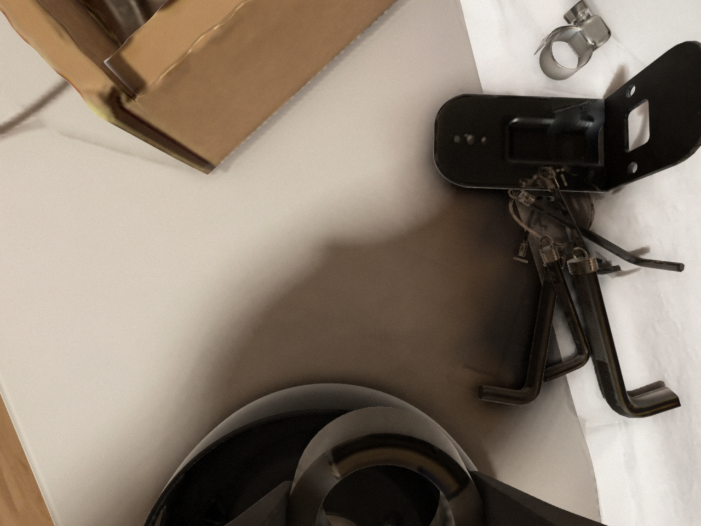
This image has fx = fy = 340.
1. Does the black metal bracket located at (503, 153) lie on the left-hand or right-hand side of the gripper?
Right.
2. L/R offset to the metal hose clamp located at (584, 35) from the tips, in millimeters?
91 millimeters right.
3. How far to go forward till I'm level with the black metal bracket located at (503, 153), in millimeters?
52 millimeters.
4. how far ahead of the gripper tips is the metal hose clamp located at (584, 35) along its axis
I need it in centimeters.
5.0 centimeters.
